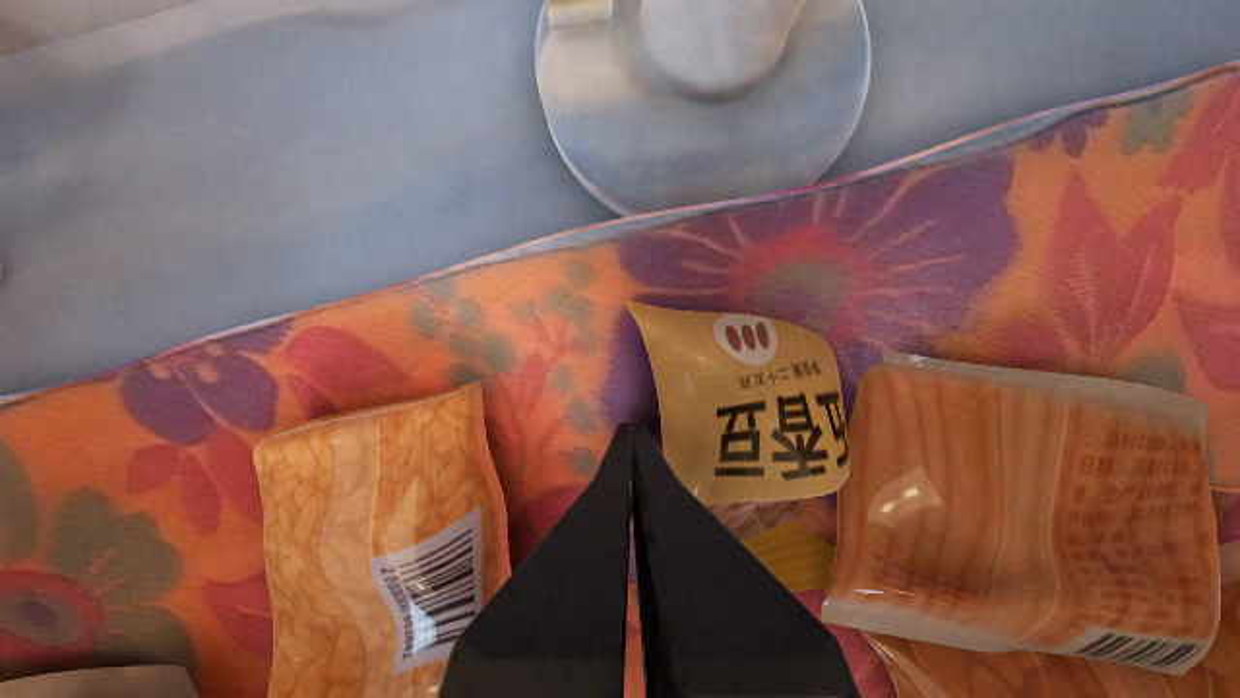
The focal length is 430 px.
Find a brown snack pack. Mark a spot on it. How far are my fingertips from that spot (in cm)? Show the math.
Where the fingertips would meet: at (631, 439), depth ≈ 12.4 cm
Brown snack pack: at (1085, 512), depth ≈ 11.5 cm
Forward = object depth - fingertip depth = 11.5 - 12.4 = -0.9 cm
Right of the fingertips ≈ 12.2 cm
Down from the fingertips ≈ 1.8 cm
Straight-line distance = √(forward² + right² + down²) = √((-0.9)² + 12.2² + 1.8²) = 12.4 cm
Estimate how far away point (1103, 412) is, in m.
0.118
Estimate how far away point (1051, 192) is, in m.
0.119
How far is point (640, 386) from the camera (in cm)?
12.6
